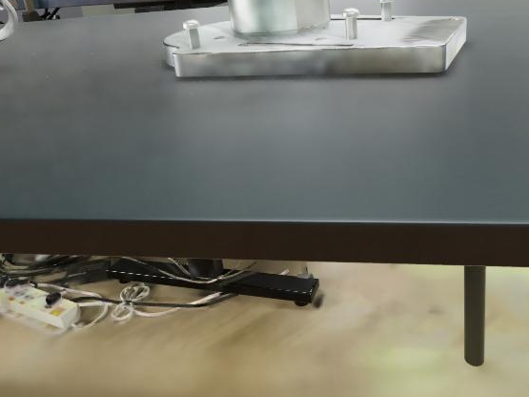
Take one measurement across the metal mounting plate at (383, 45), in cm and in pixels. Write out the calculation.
Actual span: about 27.6 cm
Edges: (165, 37), (465, 32)
Span in the image = sqrt((465 - 165)^2 + (37 - 32)^2) = 300 px
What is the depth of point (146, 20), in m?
0.792
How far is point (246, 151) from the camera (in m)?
0.259
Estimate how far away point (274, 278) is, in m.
1.243
